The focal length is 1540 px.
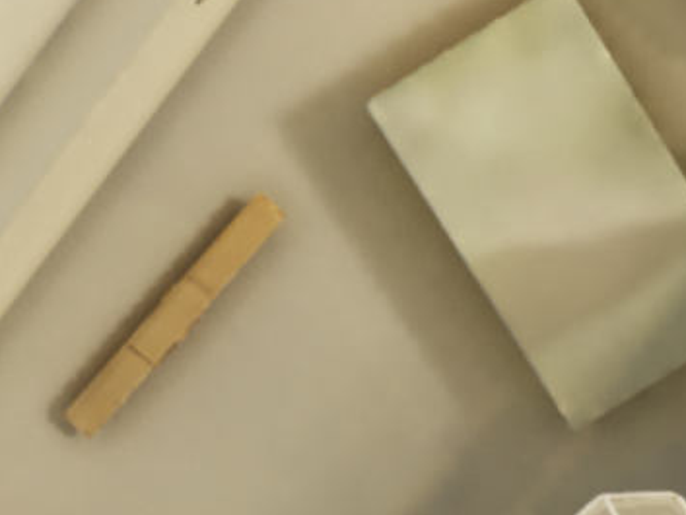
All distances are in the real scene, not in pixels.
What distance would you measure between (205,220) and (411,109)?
0.070 m

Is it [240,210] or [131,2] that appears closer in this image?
[131,2]

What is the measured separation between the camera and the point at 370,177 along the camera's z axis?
0.404 meters

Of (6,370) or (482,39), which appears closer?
(482,39)

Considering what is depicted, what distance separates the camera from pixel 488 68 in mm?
367

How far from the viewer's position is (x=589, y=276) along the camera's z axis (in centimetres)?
37.1

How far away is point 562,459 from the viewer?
408 millimetres

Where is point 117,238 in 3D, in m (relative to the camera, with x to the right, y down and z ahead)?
(-0.058, -0.005, 0.410)

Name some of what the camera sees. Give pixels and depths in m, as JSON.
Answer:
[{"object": "small box", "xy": [601, 240], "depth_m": 0.370}, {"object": "wooden clothespin", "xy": [107, 399], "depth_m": 0.404}]

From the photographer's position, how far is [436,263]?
1.329 feet

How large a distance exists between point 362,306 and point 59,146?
10.5 cm

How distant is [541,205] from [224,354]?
0.097 meters

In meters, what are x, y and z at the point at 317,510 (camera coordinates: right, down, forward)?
(-0.007, 0.068, 0.414)

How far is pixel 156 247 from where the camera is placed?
1.343 feet

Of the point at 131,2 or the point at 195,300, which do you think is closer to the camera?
the point at 131,2

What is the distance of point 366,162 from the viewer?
1.324 ft

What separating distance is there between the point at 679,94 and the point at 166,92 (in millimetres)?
132

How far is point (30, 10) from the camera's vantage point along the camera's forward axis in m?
0.304
